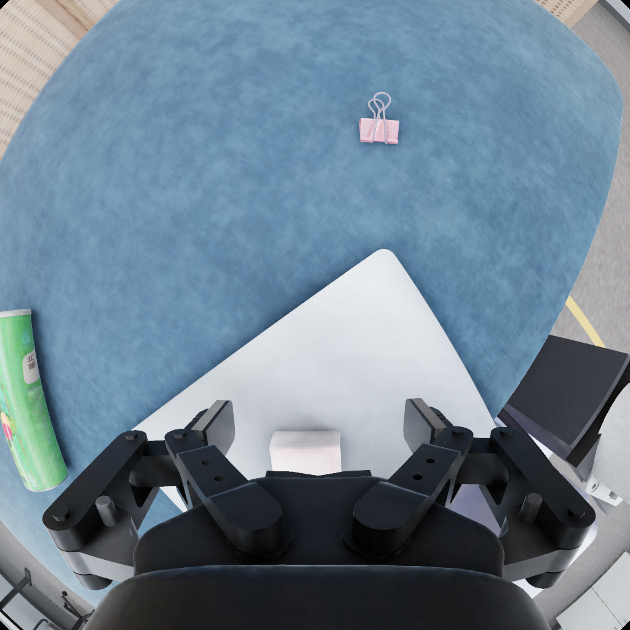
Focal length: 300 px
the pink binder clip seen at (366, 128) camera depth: 211 millimeters.
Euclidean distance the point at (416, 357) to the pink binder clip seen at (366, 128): 187 millimeters.
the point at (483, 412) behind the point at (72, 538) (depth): 184 millimeters.
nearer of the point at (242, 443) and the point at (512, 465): The point at (512, 465).
